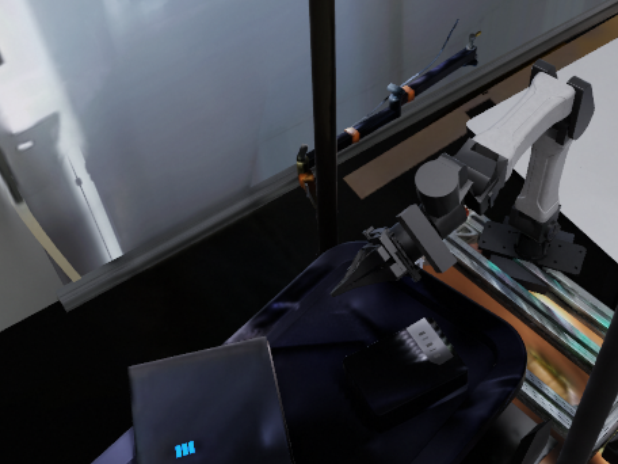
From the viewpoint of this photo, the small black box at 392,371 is 1.3 metres away.
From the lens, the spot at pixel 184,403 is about 1.3 metres away.
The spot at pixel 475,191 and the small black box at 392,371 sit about 0.3 metres from each other.
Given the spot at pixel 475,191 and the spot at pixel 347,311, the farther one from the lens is the spot at pixel 347,311.
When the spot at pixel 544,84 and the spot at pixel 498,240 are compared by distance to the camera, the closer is the spot at pixel 544,84.
